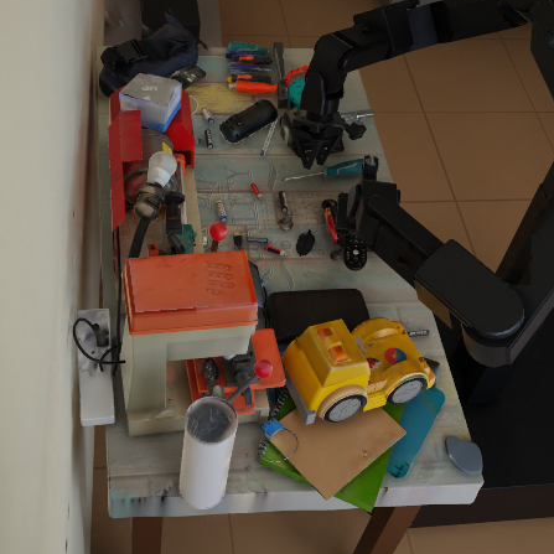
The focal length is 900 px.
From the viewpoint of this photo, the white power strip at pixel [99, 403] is 1.52 metres away.
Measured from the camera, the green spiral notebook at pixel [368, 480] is 1.49 metres away.
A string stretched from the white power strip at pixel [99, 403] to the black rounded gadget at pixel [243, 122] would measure 0.75 metres.
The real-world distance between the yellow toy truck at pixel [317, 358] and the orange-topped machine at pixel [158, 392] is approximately 0.27 metres.
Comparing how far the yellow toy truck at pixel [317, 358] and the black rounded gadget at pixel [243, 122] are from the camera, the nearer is the yellow toy truck.
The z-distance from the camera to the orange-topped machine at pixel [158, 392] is 1.46 metres.
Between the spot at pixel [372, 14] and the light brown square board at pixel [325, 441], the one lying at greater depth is the spot at pixel [372, 14].
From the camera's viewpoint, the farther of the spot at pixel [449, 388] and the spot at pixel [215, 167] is the spot at pixel [215, 167].
